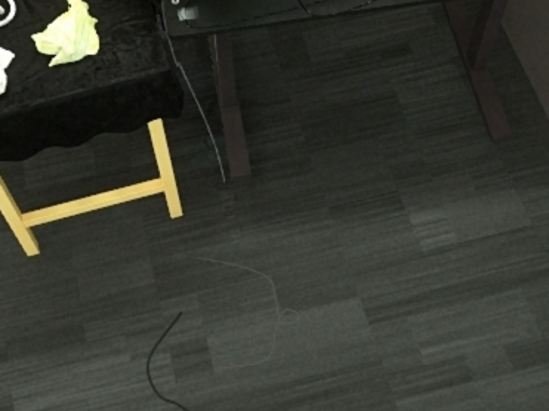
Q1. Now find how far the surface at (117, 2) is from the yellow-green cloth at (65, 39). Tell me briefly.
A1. Best guess: 0.20 metres.

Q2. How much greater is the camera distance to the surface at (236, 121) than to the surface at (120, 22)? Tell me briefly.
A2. 0.84 metres more distance.

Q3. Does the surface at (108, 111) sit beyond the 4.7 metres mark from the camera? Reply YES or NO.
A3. NO

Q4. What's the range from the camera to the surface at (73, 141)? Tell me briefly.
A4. Approximately 2.27 metres.

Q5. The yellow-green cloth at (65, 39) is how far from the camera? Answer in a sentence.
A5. It's about 2.15 metres away.

